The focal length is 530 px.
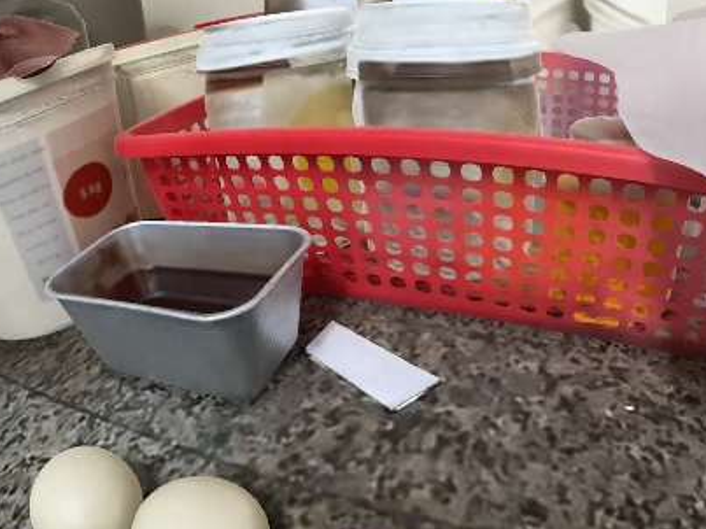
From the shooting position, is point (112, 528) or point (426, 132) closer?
point (112, 528)

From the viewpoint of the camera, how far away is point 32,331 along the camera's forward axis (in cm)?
33.3

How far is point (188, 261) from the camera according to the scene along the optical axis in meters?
0.316

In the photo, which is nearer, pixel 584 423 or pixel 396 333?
pixel 584 423

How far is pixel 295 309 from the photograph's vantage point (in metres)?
0.278

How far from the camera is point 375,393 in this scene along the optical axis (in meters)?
0.253

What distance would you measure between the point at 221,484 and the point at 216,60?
25.2 cm

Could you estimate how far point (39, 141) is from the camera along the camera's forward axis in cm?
28.4

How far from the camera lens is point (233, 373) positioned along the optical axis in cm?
24.2

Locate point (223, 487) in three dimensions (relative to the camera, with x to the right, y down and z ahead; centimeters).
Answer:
(-4.8, 8.0, 17.7)

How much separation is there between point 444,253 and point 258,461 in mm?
161

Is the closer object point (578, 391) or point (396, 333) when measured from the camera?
point (578, 391)

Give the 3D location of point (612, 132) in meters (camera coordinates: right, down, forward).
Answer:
(0.128, -0.069, 0.240)

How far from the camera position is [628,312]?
24.8 cm

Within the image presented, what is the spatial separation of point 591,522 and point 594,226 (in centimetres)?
13.3

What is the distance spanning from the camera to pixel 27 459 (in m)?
0.234

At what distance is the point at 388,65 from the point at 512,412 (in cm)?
18.6
